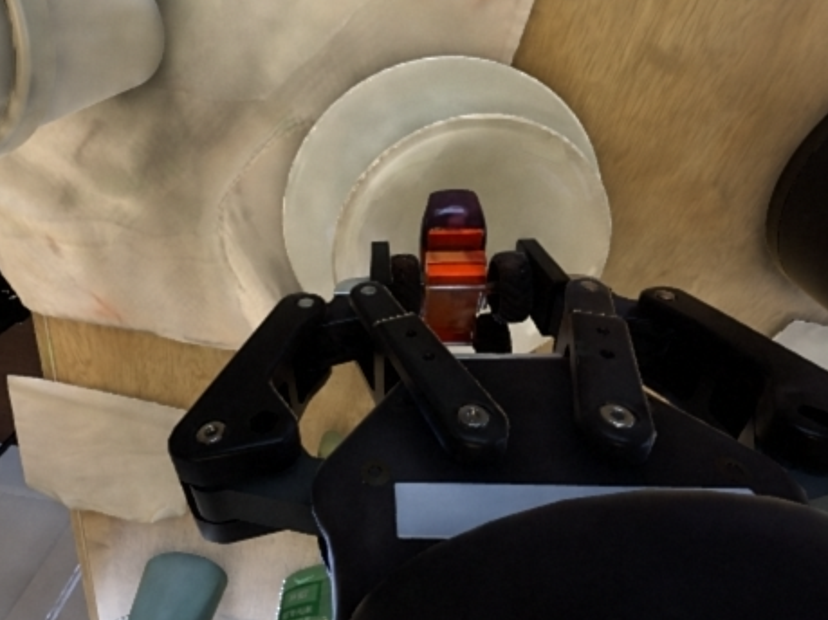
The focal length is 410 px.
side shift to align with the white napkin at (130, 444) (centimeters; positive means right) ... -23.5
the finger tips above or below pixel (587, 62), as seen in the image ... below
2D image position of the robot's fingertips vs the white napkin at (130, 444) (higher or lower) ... higher
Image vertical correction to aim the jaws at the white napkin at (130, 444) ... down
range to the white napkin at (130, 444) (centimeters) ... 34.5
